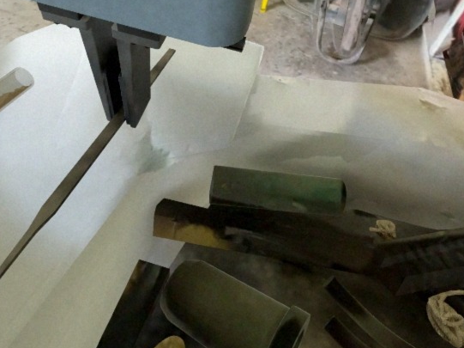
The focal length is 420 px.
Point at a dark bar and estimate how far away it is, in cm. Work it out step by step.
Pixel: (133, 308)
Opposite edges: (114, 311), (146, 326)
Size in the image = √((146 - 114)² + (326 - 311)²) = 35 px
Actual size ≈ 2.5 cm
Depth = focal length × actual size / size in the image = 420 × 2.5 / 35 = 30.0 cm
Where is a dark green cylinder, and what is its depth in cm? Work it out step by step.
Pixel: (248, 182)
Opposite edges: (211, 184), (346, 197)
Size in the image = √((346 - 211)² + (197 - 184)²) = 136 px
Actual size ≈ 12.6 cm
Depth = focal length × actual size / size in the image = 420 × 12.6 / 136 = 38.9 cm
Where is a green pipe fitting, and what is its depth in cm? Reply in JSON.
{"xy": [220, 296], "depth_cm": 27.7}
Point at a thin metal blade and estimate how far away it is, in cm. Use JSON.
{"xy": [42, 215], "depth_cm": 22.2}
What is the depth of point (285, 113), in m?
0.418
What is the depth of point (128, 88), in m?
0.269
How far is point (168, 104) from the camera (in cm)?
36.7
